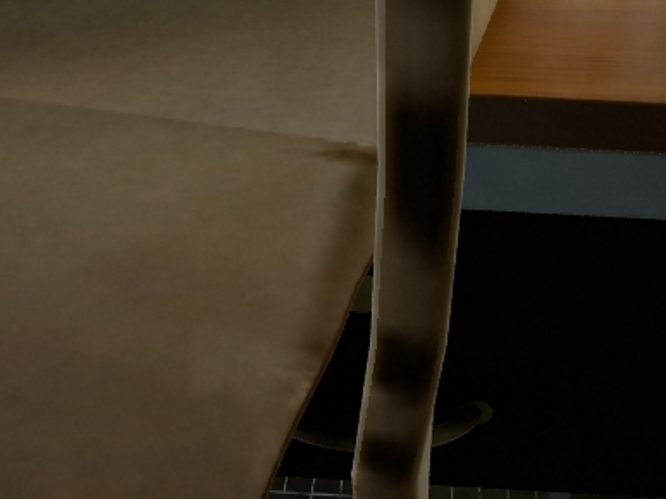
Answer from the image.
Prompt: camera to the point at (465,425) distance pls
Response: approx. 349 millimetres

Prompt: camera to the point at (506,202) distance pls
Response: approx. 305 millimetres

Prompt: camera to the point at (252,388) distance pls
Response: approx. 169 millimetres

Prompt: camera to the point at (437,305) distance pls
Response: approx. 34 millimetres

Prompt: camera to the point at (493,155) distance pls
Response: approx. 295 millimetres

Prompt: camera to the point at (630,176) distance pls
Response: approx. 293 millimetres

